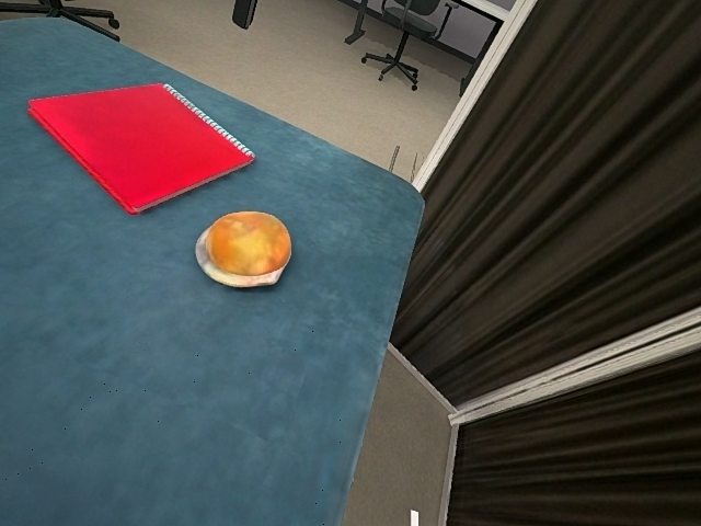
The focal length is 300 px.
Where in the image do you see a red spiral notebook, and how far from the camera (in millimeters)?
(125,133), 370 millimeters

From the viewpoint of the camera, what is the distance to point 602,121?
1.537 feet

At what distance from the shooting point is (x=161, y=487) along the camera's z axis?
0.646 ft

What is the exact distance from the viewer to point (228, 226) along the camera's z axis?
0.282m

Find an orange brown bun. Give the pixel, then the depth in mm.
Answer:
(253, 256), 284 mm

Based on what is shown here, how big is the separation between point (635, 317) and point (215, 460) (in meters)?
0.708

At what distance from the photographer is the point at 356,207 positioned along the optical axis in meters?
0.435

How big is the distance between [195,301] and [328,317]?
12.7cm

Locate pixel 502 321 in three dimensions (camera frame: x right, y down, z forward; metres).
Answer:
(0.379, 0.146, 0.746)

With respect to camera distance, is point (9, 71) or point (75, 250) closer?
point (75, 250)

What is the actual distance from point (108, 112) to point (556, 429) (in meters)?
0.976

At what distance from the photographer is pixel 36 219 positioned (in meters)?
0.282

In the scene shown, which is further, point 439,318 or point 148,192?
point 439,318

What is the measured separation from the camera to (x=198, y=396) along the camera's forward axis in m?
0.234

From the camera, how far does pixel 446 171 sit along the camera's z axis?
2.228 feet

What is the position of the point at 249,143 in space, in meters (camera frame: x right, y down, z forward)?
(-0.153, -0.181, 0.452)

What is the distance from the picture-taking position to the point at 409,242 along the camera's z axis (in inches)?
16.61

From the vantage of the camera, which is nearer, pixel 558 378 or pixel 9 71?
pixel 9 71

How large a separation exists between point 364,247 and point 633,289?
515mm
